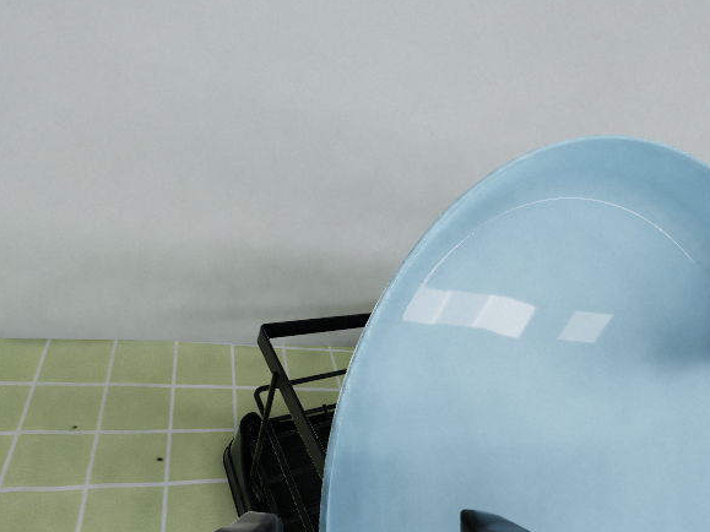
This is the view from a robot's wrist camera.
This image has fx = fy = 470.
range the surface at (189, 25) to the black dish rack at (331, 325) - 7.5 in
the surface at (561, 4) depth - 12.2 in
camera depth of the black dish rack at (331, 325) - 11.9 in
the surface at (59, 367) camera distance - 13.7 in
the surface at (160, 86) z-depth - 10.8 in
